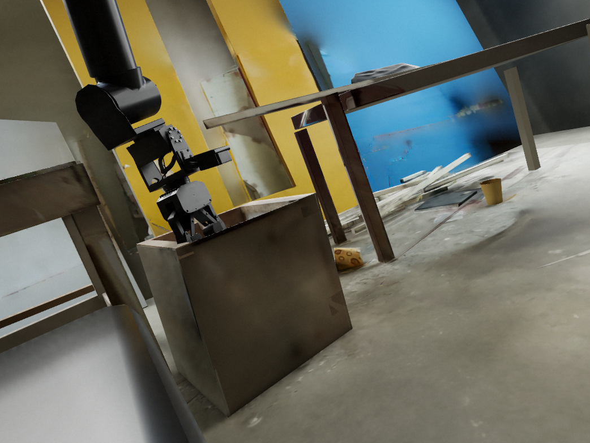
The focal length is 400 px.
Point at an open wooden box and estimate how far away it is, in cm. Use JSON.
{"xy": [224, 333], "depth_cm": 71.9}
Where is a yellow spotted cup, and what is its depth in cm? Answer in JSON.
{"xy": [344, 256], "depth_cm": 127.9}
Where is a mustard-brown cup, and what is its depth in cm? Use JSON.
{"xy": [494, 191], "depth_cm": 152.1}
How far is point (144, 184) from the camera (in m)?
1.595
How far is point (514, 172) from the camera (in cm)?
200.3
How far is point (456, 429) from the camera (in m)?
0.538
